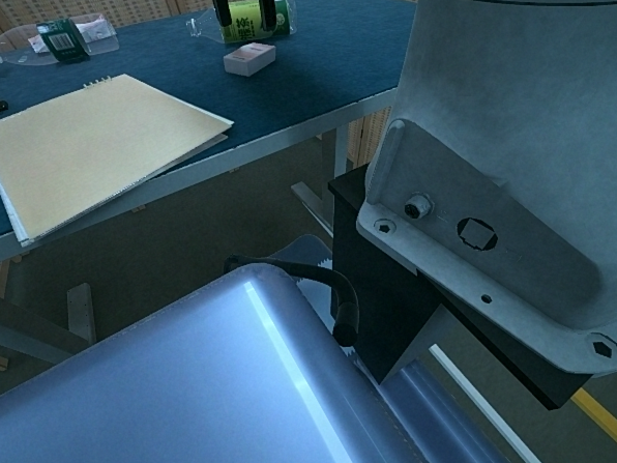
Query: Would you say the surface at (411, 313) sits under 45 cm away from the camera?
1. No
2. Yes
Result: 2
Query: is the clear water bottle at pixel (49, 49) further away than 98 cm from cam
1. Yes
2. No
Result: 2
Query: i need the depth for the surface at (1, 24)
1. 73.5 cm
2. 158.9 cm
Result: 1
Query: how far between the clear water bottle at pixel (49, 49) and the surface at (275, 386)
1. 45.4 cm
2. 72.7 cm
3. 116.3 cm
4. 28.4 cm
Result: 2
